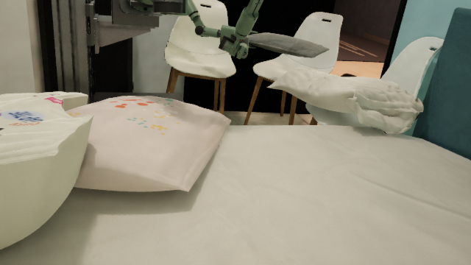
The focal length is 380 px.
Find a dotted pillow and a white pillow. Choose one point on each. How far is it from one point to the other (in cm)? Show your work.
Dotted pillow: at (180, 145), depth ~ 98.1 cm
White pillow: at (381, 98), depth ~ 151.4 cm
Offset across the image ~ 74.4 cm
Depth offset = 151.4 - 98.1 = 53.3 cm
Straight-line distance = sqrt(offset across the image**2 + depth offset**2) = sqrt(74.4**2 + 53.3**2) = 91.5 cm
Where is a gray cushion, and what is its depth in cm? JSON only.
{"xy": [309, 48], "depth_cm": 181.8}
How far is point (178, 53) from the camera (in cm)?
247.9
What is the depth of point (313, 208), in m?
0.932
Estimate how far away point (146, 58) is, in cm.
261.8
